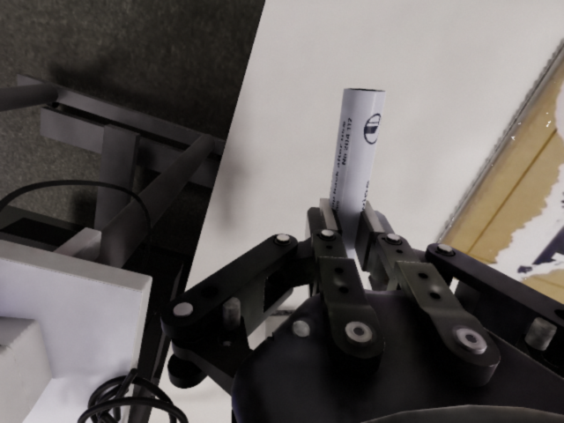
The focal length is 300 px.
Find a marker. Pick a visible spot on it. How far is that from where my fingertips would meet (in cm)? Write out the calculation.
Where the fingertips would meet: at (342, 215), depth ≈ 17.0 cm
Marker: at (351, 193), depth ≈ 14.6 cm
Ahead = object depth − fingertip depth = 14.6 − 17.0 = -2.4 cm
Right of the fingertips ≈ 0.0 cm
Down from the fingertips ≈ -1.1 cm
Distance = √(ahead² + right² + down²) = √((-2.4)² + 0.0² + (-1.1)²) = 2.6 cm
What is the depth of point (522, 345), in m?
0.092
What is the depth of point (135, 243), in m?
0.390
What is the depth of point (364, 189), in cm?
14.7
